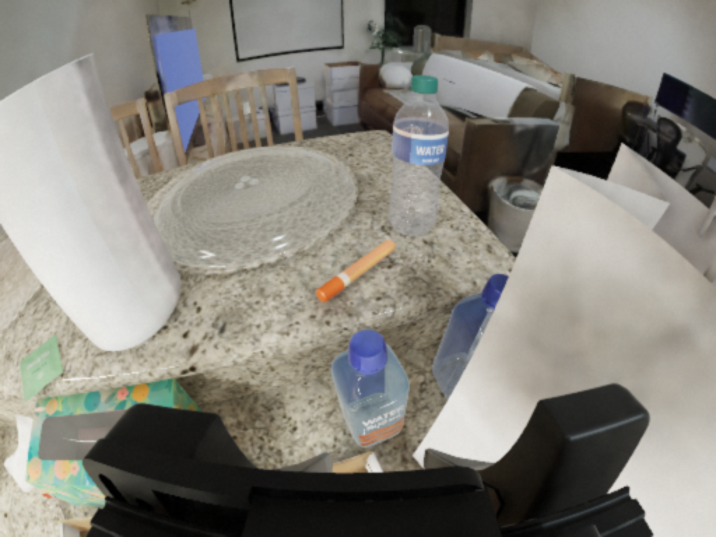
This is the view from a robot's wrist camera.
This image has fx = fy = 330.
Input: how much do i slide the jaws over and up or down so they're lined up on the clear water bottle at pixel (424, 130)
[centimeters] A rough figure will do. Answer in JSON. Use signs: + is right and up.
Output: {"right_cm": 6, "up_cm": 17}
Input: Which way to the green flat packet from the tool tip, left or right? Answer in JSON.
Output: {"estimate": "left"}
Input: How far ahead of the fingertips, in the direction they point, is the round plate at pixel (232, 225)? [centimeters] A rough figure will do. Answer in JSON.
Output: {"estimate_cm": 29}
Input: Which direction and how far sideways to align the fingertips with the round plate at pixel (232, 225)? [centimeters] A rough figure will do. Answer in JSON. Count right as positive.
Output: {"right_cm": -17}
